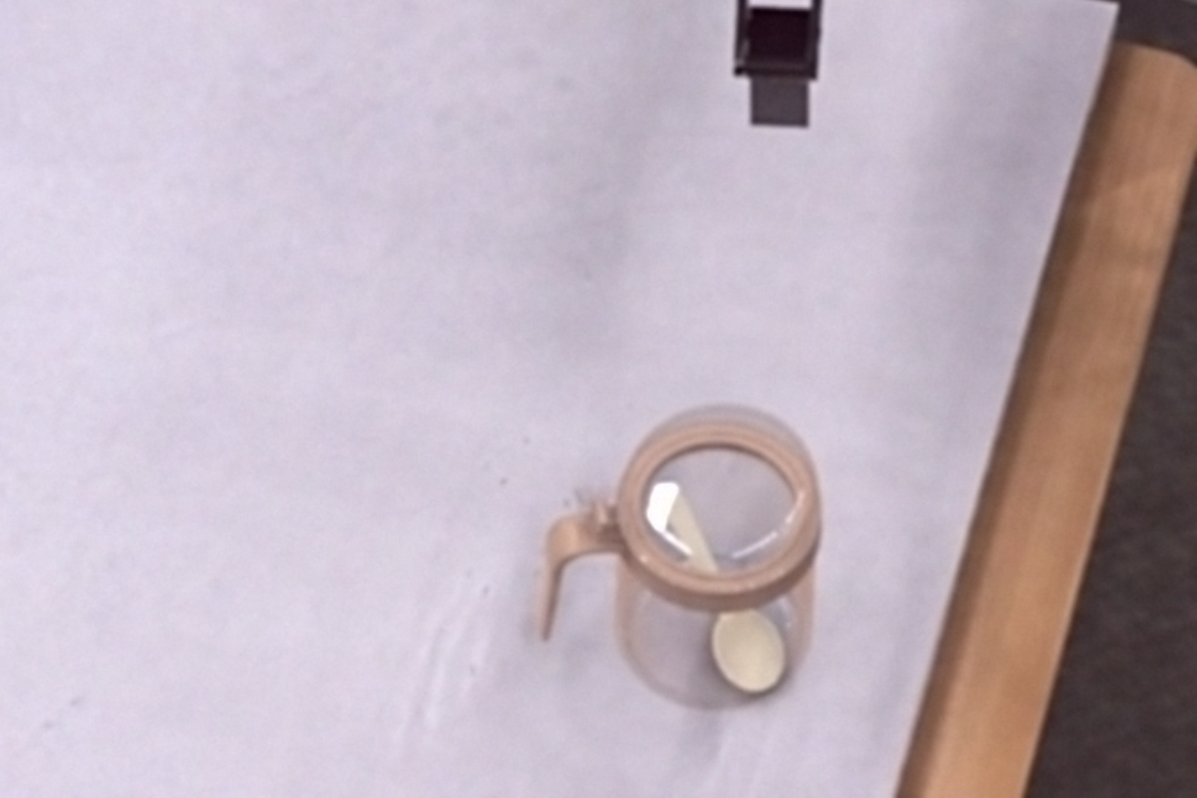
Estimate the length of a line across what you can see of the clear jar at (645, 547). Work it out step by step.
Actual span ≈ 10.6 cm
Opposite edges: (546, 535), (815, 569)
Apparent span = √((815 − 546)² + (569 − 535)²) = 271 px
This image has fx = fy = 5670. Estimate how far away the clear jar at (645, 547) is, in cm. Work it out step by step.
Distance from the camera = focal length × actual span / apparent span = 5670 × 10.6 / 271 = 221.8 cm
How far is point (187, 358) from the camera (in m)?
2.37
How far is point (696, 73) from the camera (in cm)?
246.2
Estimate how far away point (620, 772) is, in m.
2.25
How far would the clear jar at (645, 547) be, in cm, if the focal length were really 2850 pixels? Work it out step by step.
Distance from the camera = focal length × actual span / apparent span = 2850 × 10.6 / 271 = 111.5 cm
